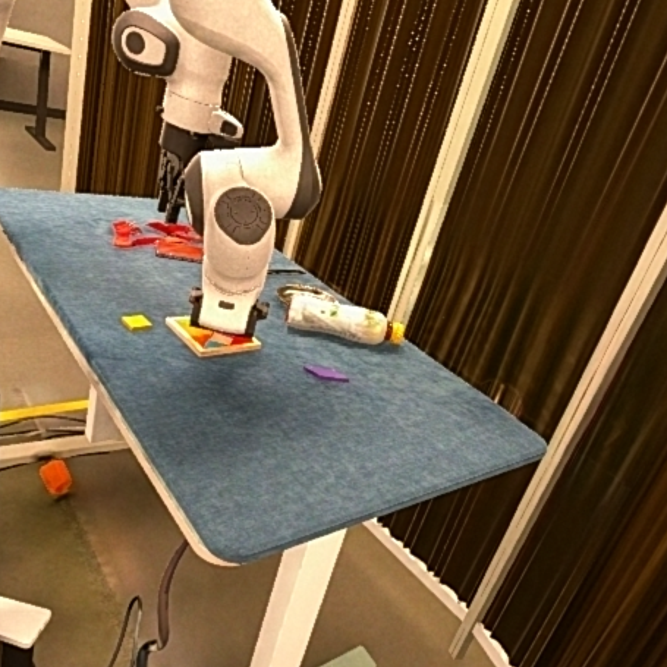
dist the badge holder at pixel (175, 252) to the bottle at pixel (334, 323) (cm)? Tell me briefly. It's about 41.7cm.
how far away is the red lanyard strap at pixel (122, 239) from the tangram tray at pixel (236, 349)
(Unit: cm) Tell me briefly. 48.9cm
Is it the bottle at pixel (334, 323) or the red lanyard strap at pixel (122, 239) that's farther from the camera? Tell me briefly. I think the red lanyard strap.
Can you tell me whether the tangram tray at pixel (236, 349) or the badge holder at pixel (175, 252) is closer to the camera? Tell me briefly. The tangram tray sits closer.
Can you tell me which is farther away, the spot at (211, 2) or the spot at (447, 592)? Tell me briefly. It's the spot at (447, 592).
